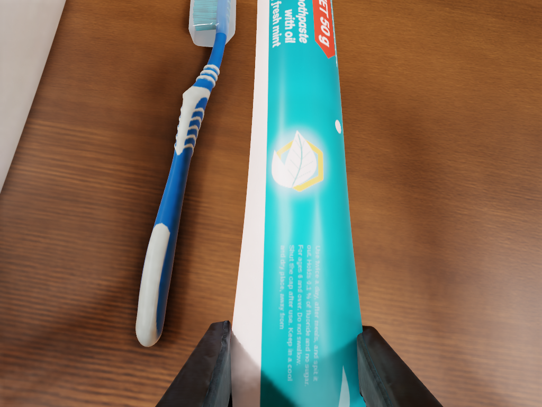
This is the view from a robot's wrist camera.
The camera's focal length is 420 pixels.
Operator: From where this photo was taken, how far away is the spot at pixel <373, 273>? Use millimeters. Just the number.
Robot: 183
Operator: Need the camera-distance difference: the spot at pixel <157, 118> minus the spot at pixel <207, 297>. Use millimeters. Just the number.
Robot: 29
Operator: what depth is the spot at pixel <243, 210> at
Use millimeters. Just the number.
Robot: 190
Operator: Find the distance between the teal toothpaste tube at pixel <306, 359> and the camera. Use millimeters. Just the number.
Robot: 86
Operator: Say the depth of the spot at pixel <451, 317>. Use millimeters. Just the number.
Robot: 179
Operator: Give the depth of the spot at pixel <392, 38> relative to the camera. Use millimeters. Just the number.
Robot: 232
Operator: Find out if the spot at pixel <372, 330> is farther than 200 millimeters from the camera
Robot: no
